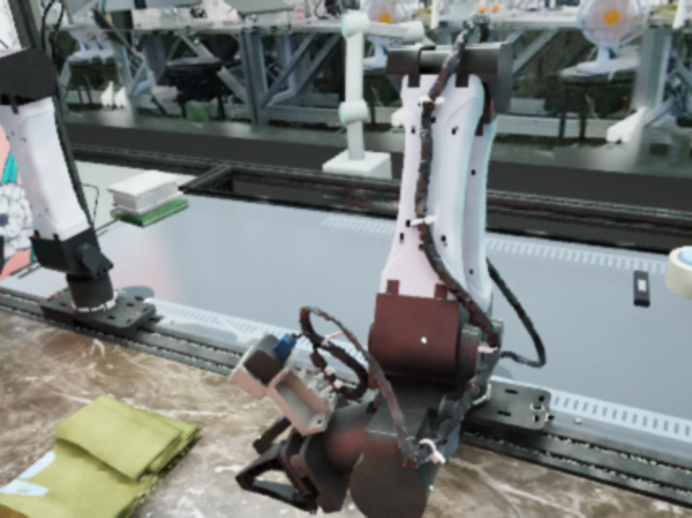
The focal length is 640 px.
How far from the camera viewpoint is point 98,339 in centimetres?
99.6

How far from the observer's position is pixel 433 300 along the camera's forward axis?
0.490 meters

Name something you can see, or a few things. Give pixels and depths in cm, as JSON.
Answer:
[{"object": "green book", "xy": [182, 206], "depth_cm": 142.7}, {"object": "white rectangular block", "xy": [148, 178], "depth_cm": 141.1}, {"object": "black rectangular bar", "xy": [640, 292], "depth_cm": 94.9}]

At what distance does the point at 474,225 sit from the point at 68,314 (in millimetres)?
699

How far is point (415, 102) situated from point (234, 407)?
48.1 cm

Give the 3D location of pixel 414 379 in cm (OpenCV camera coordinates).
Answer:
(5.5, 9.8, 52.1)

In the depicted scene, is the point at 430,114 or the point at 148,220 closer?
the point at 430,114

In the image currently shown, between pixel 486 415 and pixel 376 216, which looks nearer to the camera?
pixel 486 415

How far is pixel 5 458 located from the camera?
770 millimetres

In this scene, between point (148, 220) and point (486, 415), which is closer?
point (486, 415)

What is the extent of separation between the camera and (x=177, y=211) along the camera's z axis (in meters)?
1.419

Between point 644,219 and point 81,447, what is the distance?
3.448 feet

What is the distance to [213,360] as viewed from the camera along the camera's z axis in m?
0.918

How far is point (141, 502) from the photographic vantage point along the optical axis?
0.689 metres

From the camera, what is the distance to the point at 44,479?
0.717 m

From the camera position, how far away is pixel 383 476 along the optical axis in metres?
0.446

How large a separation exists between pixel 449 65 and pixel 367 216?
827mm

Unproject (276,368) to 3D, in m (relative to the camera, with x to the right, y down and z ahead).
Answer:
(-0.057, 0.090, 0.531)
